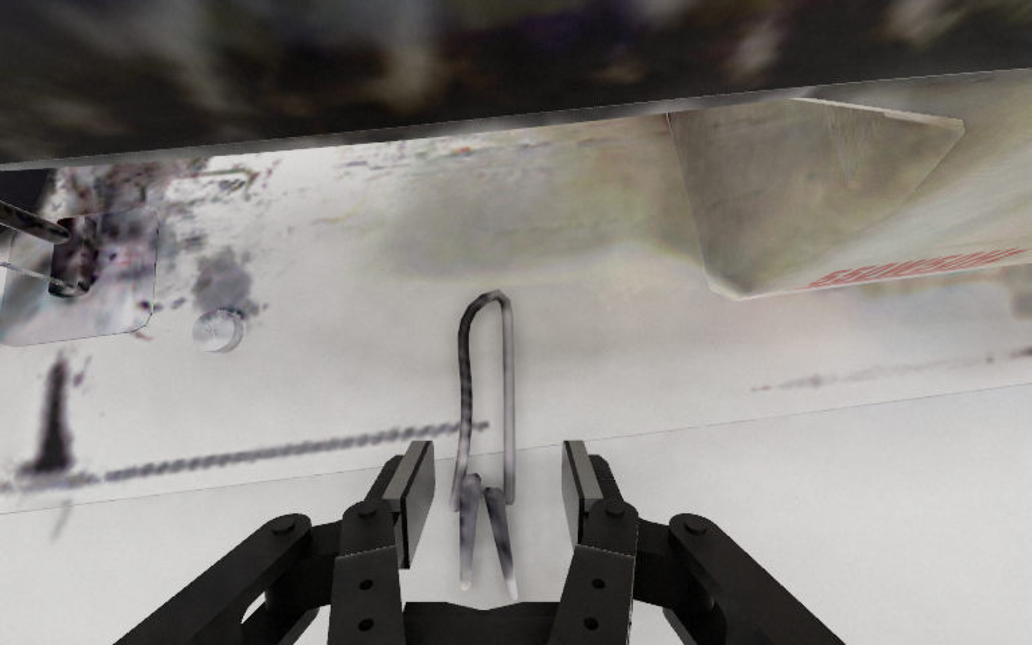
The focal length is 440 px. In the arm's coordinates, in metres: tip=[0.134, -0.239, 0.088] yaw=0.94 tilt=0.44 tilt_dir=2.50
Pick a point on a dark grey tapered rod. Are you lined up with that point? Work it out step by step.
Dark grey tapered rod: pixel (493, 501)
Spot straight below the gripper: (501, 462)
Offset right in the image ≈ -0.003 m
Offset up in the image ≈ -0.016 m
Image right, in the arm's axes = (cos(yaw), sin(yaw)) = (cos(0.94), sin(0.94)) = (0.590, 0.808)
Image up, in the arm's axes = (-sin(yaw), cos(yaw)) = (-0.808, 0.590)
Move = offset right × image right + offset up × image up = -0.003 × (0.590, 0.808) + (-0.016) × (-0.808, 0.590) = (0.011, -0.012) m
New position = tip + move = (0.134, -0.239) + (0.011, -0.012) = (0.145, -0.251) m
Distance to move = √(0.011² + (-0.012)²) = 0.016 m
Lined up (within 0.02 m)? 0.016 < 0.02, so yes
